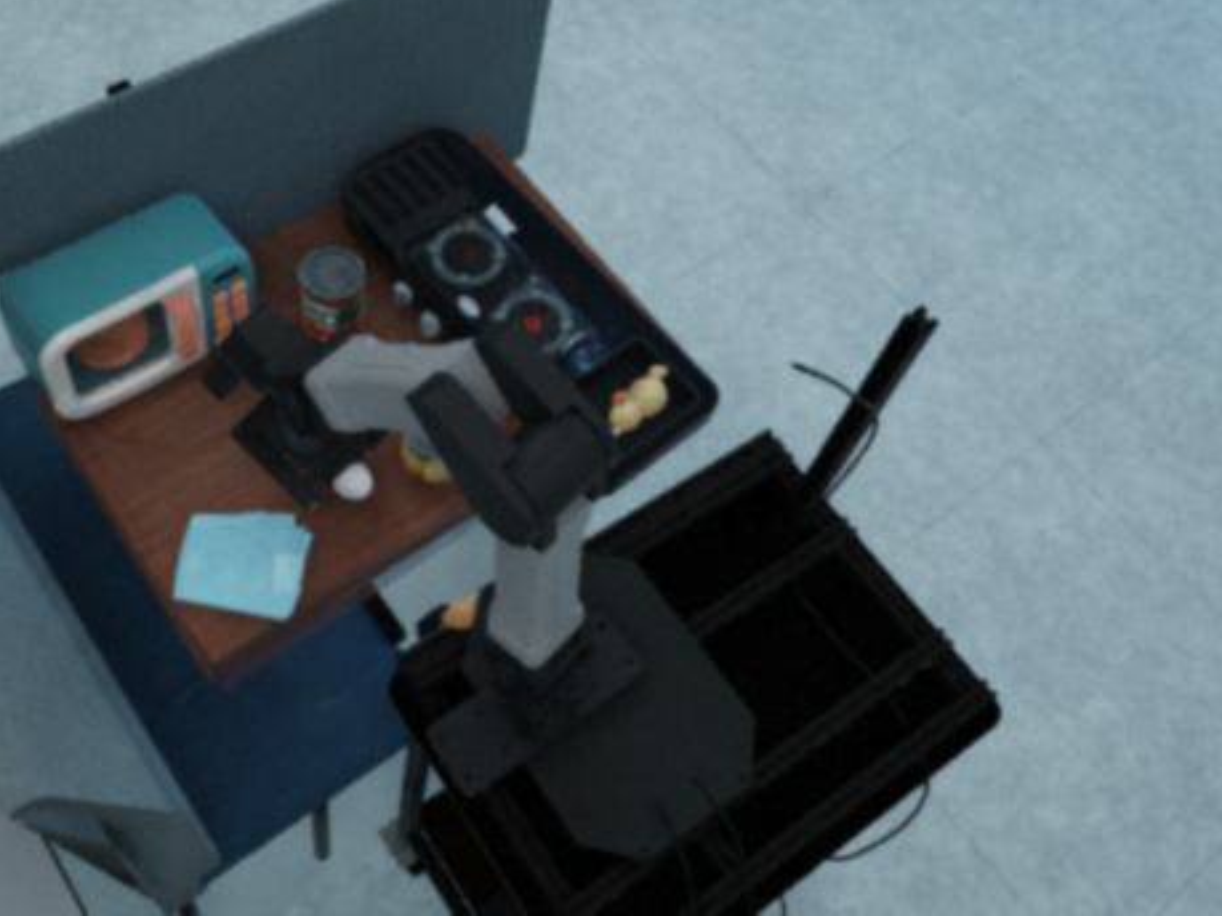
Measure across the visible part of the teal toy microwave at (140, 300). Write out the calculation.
Physical size: about 23.7 cm
Edge pixels: (18, 357), (244, 252)
Size in the image = sqrt((244 - 18)^2 + (357 - 252)^2) = 249 px
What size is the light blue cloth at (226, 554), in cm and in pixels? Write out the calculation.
Physical size: about 11.9 cm
Edge pixels: (181, 546), (303, 570)
Size in the image = sqrt((303 - 181)^2 + (570 - 546)^2) = 124 px
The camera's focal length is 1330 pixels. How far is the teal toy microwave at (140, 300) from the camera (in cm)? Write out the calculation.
Depth = focal length * physical size / size in the image = 1330 * 23.7 / 249 = 126.6 cm
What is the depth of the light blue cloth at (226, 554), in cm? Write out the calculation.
Depth = focal length * physical size / size in the image = 1330 * 11.9 / 124 = 127.6 cm
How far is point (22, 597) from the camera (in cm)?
115.3
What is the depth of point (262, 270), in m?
1.45
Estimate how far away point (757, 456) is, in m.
1.38
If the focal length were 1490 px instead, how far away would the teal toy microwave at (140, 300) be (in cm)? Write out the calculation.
Depth = focal length * physical size / size in the image = 1490 * 23.7 / 249 = 141.8 cm
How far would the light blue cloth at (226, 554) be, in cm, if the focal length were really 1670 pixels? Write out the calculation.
Depth = focal length * physical size / size in the image = 1670 * 11.9 / 124 = 160.3 cm
